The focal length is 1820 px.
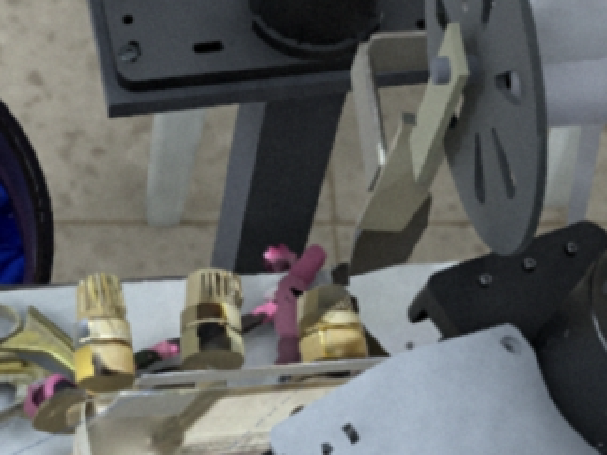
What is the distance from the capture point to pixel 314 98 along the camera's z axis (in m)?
0.92

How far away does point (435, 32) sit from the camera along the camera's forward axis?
48.0cm

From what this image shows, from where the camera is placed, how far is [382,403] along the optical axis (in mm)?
417

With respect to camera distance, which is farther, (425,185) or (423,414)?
(425,185)

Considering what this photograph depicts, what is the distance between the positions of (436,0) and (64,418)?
0.622 feet

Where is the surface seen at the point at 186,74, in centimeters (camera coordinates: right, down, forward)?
(-5.5, -7.2, 85.1)

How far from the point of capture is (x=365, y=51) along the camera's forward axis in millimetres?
571

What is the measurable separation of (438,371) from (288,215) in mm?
608

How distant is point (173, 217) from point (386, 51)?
1.13m

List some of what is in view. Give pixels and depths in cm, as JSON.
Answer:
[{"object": "metal bracket", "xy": [397, 219], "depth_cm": 58.6}, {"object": "sewing machine tension knob", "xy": [96, 328], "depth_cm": 57.6}]

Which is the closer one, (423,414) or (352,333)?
(423,414)

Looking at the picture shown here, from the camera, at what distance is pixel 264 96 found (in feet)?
2.86

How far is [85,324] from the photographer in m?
0.58

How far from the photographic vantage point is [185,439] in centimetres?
54.1

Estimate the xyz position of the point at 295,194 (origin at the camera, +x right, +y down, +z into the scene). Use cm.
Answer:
(-0.4, -1.8, 100.8)

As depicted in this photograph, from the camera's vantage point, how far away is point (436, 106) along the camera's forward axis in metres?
0.46

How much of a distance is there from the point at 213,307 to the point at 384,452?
17.7cm

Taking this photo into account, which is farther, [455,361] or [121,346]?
[121,346]
